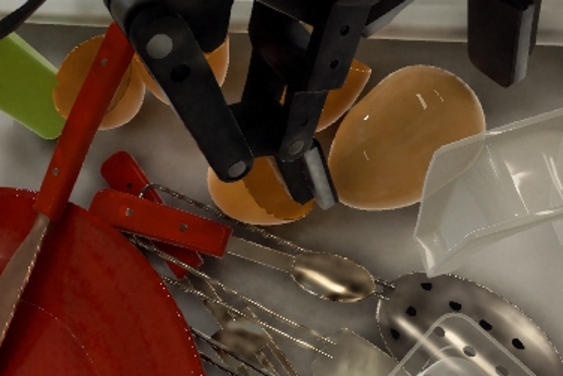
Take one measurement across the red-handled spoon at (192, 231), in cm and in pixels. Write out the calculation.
Physical span ~ 12.6 cm
Edges: (92, 198), (374, 291)
Apparent span = sqrt((374 - 92)**2 + (291 - 198)**2) = 297 px
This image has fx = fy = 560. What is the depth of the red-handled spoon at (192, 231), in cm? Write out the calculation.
Depth = focal length * physical span / apparent span = 560 * 12.6 / 297 = 23.8 cm
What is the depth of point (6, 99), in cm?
25.5
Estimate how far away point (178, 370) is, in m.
0.21
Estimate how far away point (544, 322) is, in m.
0.20
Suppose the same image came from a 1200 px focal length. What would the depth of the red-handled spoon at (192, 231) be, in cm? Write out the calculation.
Depth = focal length * physical span / apparent span = 1200 * 12.6 / 297 = 50.9 cm
